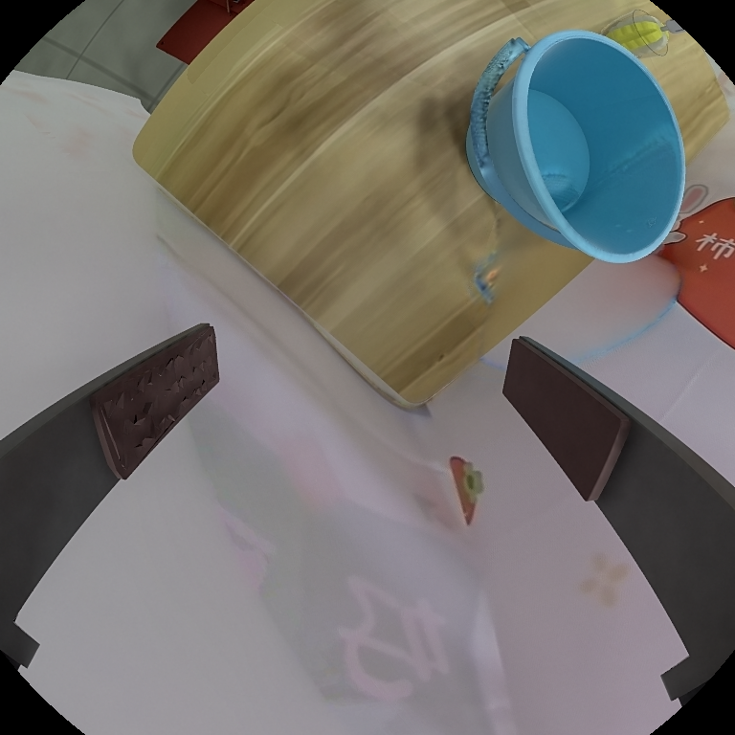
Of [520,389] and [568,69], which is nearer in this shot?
[520,389]

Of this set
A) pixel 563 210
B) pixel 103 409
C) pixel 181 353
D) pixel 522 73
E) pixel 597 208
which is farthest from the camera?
pixel 563 210

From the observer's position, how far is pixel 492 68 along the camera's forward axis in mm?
152

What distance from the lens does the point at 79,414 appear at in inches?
1.60

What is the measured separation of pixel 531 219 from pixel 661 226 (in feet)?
0.448

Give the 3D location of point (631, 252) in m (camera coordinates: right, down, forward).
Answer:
(0.228, -0.100, 0.197)

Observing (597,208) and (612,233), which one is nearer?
(612,233)

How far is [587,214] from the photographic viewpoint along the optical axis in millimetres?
268

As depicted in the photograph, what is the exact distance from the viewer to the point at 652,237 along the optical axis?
0.192 m

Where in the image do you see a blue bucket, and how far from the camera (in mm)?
(621,165), 220 mm

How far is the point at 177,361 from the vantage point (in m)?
0.072

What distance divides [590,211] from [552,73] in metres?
0.159

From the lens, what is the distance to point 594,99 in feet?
0.610

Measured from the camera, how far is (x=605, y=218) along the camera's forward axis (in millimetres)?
246

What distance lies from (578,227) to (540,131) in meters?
0.120

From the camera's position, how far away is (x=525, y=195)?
0.215 m

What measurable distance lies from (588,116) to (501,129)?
0.171m

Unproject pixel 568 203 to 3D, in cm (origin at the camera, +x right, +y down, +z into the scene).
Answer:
(24.0, -19.5, 29.2)
